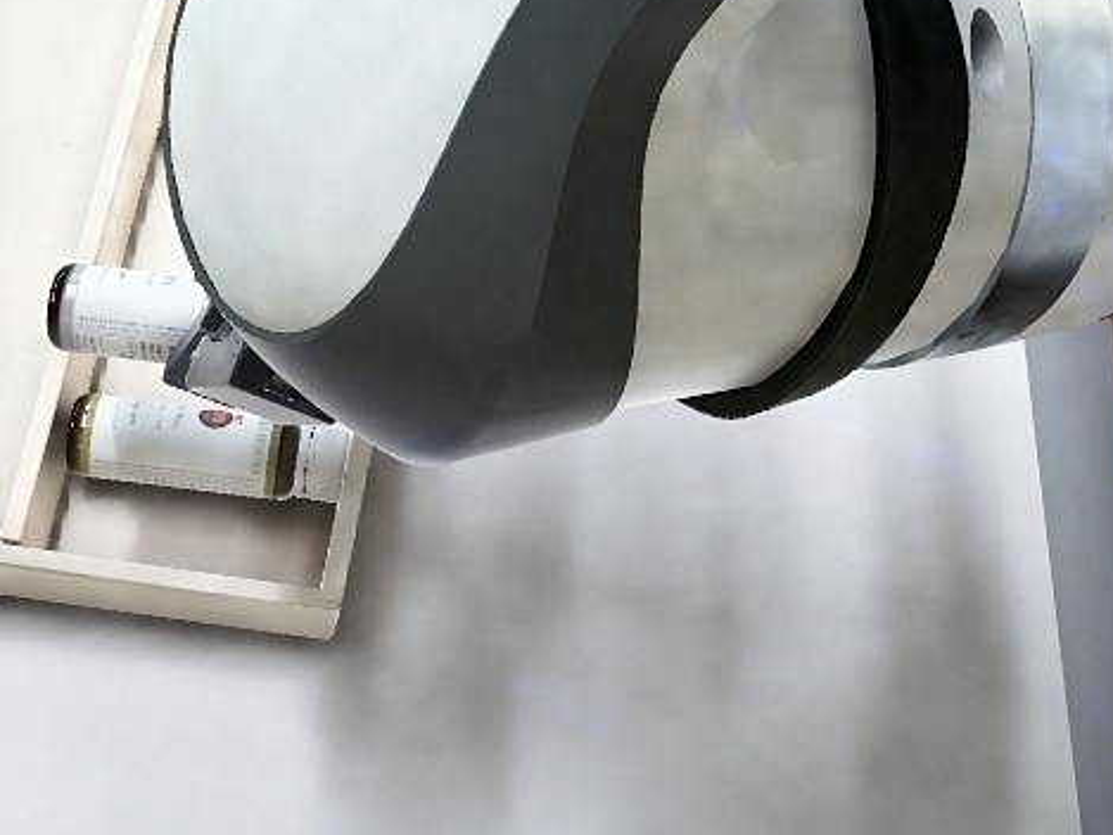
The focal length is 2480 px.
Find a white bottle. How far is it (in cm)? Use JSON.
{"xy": [91, 295], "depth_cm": 64.8}
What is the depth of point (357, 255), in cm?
34.0
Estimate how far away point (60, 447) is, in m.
0.713
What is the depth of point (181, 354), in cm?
63.8
